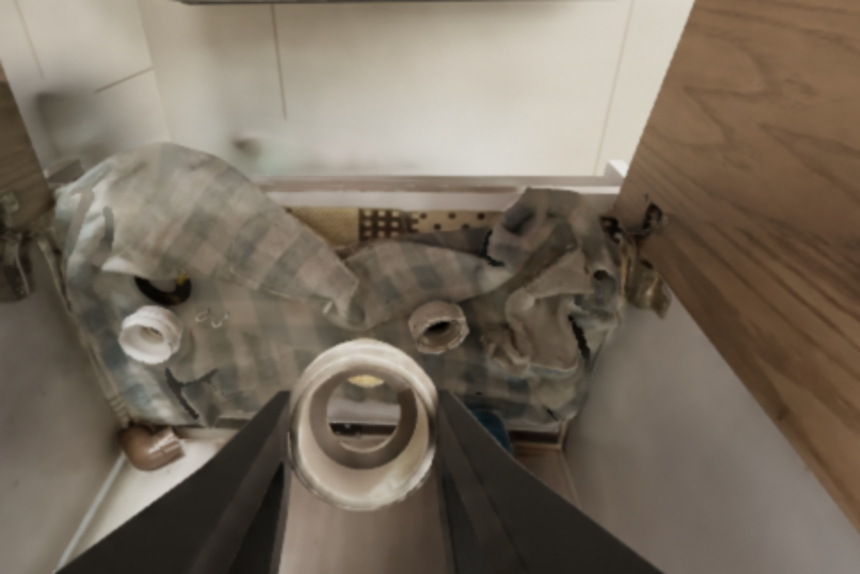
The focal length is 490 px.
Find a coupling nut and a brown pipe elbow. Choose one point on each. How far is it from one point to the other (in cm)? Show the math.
Coupling nut: at (443, 313), depth ≈ 40.3 cm
Brown pipe elbow: at (148, 455), depth ≈ 50.1 cm
Gap across the image ≈ 32.9 cm
Depth gap = 50.1 - 40.3 = 9.8 cm
Total distance = √(gap across the image² + depth gap²) = √(32.9² + 9.8²) = 34.3 cm
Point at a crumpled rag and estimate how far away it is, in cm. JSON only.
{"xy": [526, 342], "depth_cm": 44.1}
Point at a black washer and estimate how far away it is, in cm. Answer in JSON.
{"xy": [185, 283], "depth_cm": 42.3}
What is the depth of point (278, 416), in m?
0.093
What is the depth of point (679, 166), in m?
0.300
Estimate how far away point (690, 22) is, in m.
0.307
